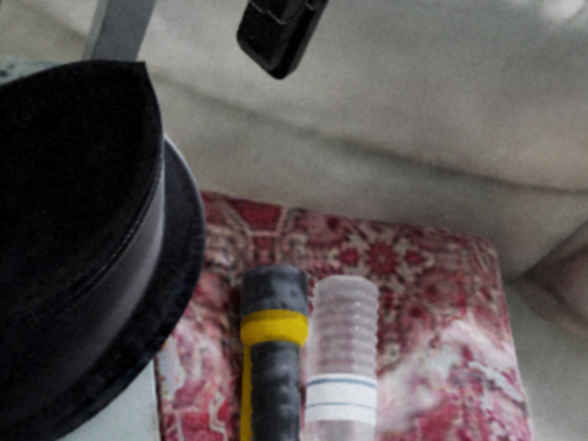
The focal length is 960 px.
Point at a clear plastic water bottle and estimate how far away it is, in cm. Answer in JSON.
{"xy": [350, 334], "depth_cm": 85.4}
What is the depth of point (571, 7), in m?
0.90
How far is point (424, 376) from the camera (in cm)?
89.2
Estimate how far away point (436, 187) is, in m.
1.04
